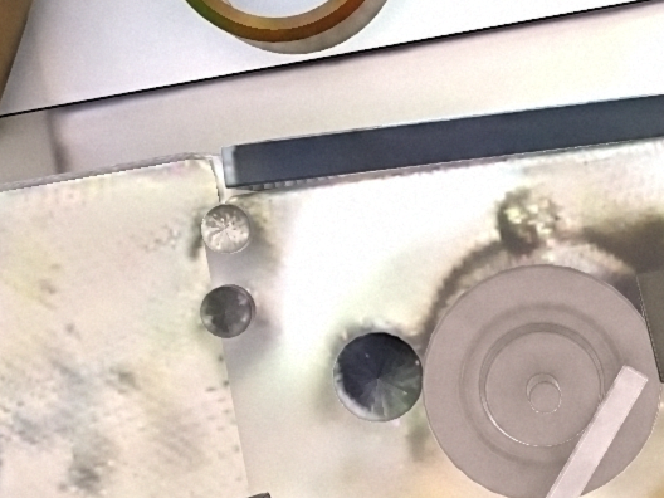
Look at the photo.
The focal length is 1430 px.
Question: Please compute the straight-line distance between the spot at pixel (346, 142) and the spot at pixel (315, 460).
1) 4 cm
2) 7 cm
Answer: 2) 7 cm

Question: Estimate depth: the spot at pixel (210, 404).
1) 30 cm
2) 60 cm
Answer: 1) 30 cm

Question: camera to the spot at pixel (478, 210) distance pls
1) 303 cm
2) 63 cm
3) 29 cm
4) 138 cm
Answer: 3) 29 cm

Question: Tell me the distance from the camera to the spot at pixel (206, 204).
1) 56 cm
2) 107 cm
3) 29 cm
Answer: 3) 29 cm

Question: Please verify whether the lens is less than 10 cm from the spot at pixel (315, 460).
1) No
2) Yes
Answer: 1) No

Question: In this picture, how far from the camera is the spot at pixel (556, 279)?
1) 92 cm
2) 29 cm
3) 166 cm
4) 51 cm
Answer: 2) 29 cm

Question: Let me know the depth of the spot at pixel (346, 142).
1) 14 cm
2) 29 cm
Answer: 2) 29 cm

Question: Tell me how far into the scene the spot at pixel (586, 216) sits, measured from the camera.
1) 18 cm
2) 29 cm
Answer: 2) 29 cm

